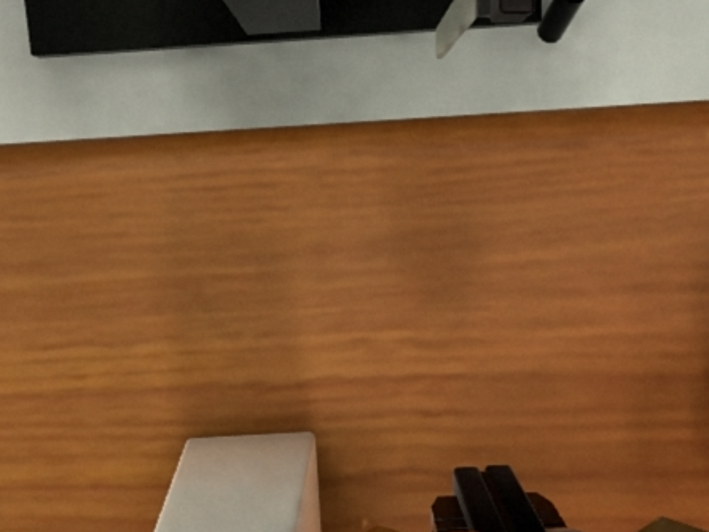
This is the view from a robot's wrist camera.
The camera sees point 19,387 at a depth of 20cm.
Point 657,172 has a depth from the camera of 20cm.
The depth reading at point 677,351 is 21cm.
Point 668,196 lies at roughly 20cm from the camera.
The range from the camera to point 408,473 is 21cm.
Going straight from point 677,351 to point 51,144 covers 18cm.
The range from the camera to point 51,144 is 20cm.
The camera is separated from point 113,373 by 20cm.
